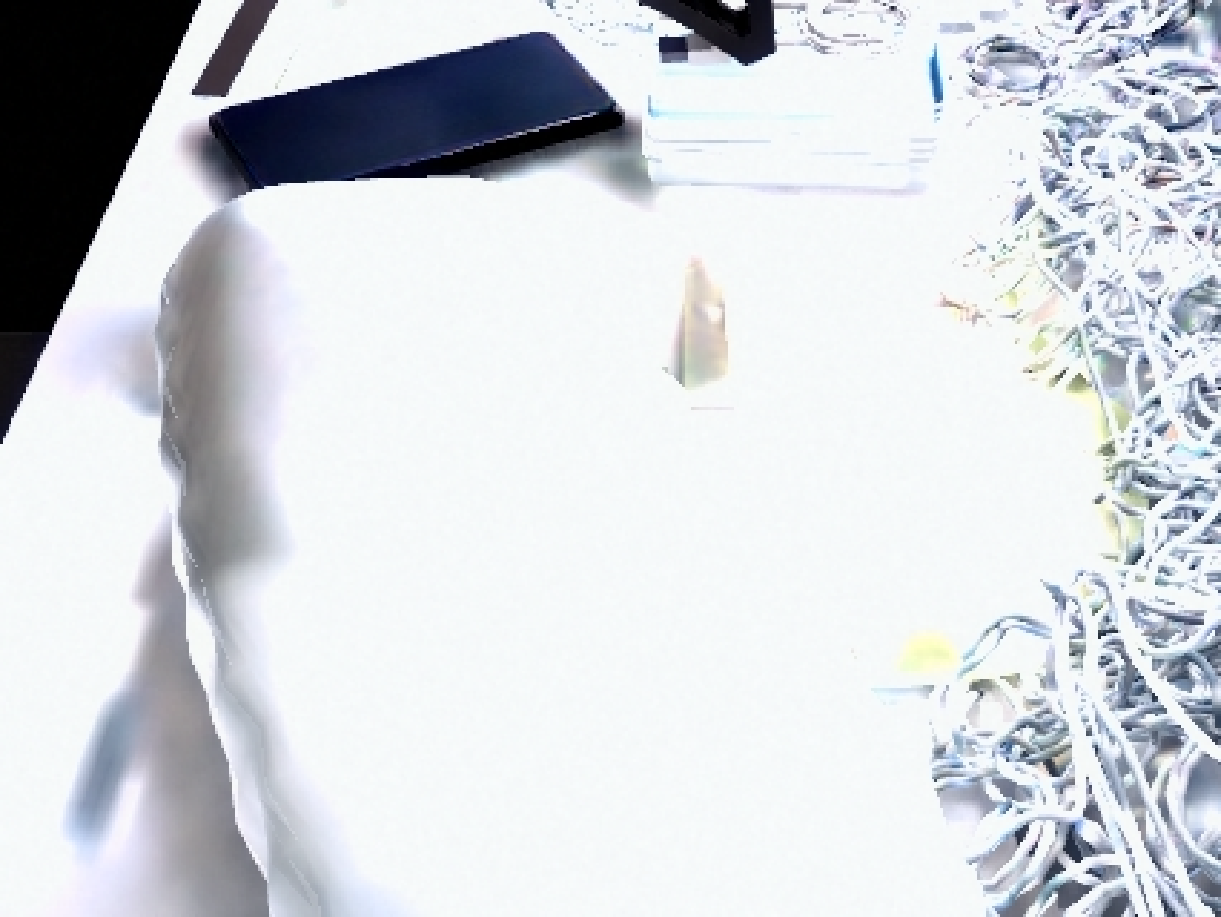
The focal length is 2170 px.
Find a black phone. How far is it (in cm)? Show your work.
Location: (531, 70)
Opposite edges: (235, 165), (593, 76)
Span in the image = √((593 - 235)² + (165 - 76)²) = 369 px
True span ≈ 16.3 cm
Distance = focal length · true span / span in the image = 2170 · 16.3 / 369 = 95.9 cm
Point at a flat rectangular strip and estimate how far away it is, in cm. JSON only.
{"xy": [216, 81], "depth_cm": 96.9}
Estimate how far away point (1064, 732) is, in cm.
67.0
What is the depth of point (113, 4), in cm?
165.0
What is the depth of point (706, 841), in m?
0.579
